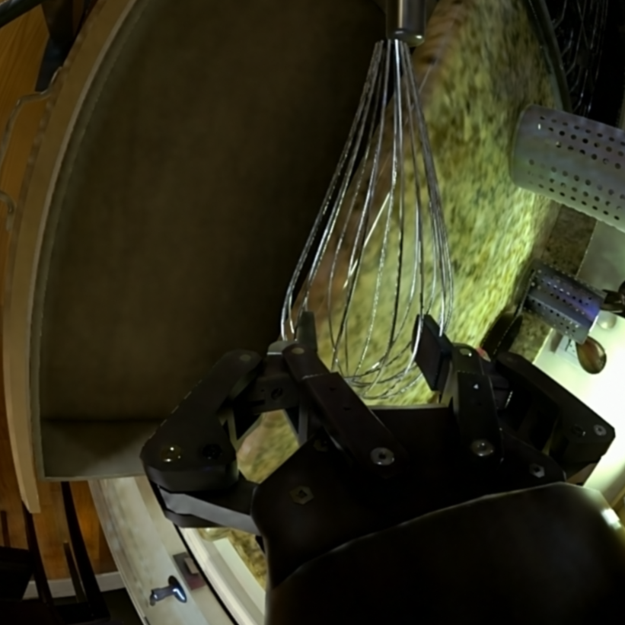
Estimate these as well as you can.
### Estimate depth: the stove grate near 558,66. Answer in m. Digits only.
0.295

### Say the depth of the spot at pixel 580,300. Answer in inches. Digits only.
20.1

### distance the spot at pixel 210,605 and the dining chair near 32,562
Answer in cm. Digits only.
102.6

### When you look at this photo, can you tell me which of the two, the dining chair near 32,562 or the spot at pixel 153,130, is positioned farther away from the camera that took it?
dining chair near 32,562

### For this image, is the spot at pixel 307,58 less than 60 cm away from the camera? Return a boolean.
true

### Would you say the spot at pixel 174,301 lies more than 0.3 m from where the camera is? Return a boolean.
true

